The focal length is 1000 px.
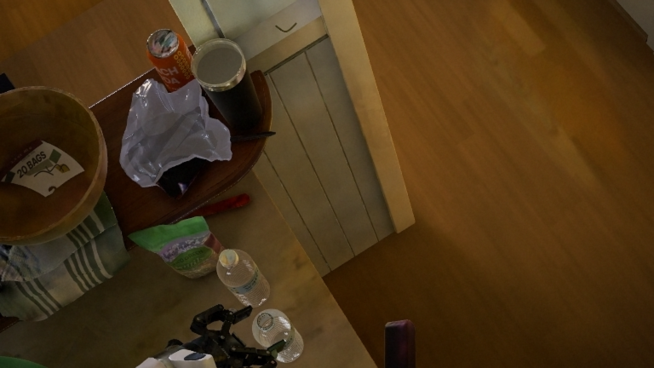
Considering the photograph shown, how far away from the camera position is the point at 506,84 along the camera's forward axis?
2849mm

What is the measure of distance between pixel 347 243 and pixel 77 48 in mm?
1163

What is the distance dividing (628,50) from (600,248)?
0.599 metres

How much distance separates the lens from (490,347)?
2.565 metres

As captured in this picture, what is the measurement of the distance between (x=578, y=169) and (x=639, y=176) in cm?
16.0

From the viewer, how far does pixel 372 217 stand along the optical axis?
2578 mm

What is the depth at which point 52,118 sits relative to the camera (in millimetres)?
1734

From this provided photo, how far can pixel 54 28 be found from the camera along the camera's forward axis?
3216 millimetres

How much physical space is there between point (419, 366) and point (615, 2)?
47.02 inches

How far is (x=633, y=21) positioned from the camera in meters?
2.836

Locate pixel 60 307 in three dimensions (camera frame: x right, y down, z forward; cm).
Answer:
(-45.3, 21.0, 170.0)

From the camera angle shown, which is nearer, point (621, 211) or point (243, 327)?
point (243, 327)

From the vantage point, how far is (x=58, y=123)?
1738 mm

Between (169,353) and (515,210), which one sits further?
(515,210)

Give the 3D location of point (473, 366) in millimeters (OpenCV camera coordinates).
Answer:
(374, 468, 2553)

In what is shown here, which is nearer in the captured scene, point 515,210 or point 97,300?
point 97,300

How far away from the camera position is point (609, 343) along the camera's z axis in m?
2.515

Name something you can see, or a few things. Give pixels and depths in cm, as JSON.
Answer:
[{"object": "crumpled plastic bag", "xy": [179, 125], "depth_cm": 168.5}, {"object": "food bag", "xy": [176, 240], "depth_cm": 166.2}, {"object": "black tumbler", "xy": [241, 94], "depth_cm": 162.2}, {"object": "clear water bottle", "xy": [267, 330], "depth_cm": 155.7}]
